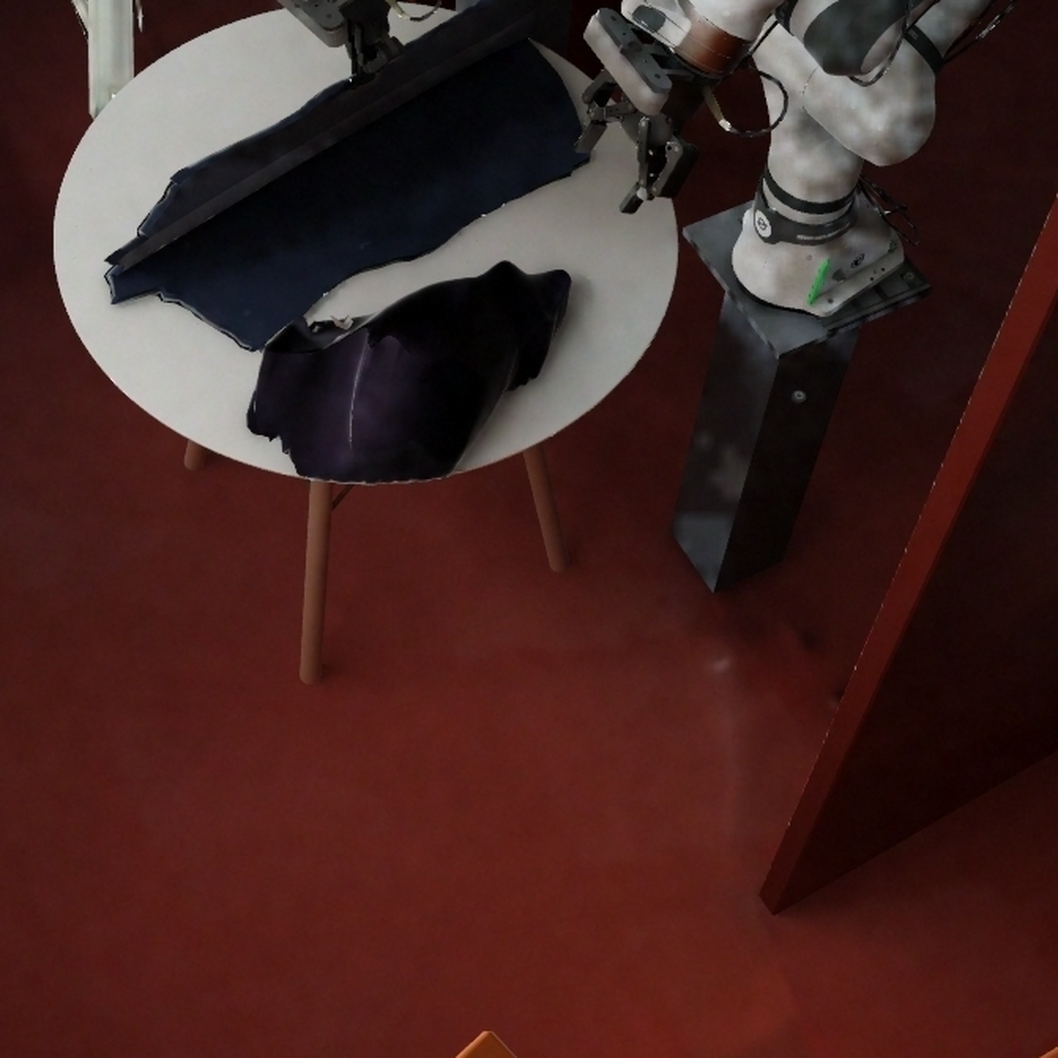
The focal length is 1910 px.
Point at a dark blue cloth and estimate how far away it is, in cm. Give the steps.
Position in the image: (264, 223)
Endpoints: (304, 104), (395, 263)
Size in the image = √((395 − 304)² + (263 − 104)²) = 183 px
True size ≈ 24.0 cm
Depth = focal length × true size ÷ size in the image = 1910 × 24.0 ÷ 183 = 250.5 cm
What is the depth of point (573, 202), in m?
2.52
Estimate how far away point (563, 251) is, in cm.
247.0
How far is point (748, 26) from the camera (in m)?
1.82
